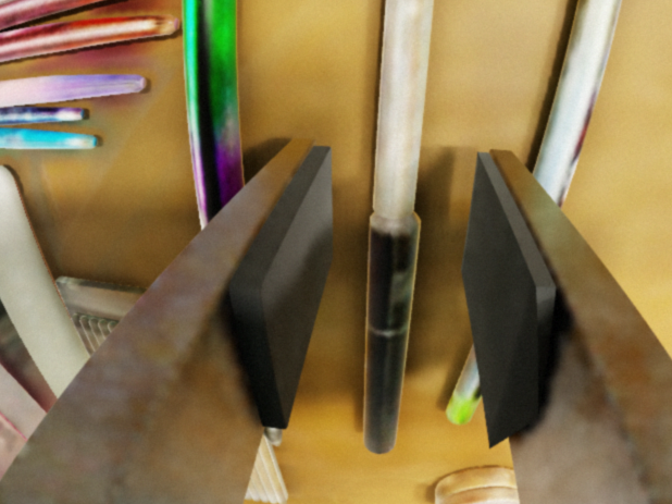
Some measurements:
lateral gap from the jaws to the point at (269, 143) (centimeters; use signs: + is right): -3
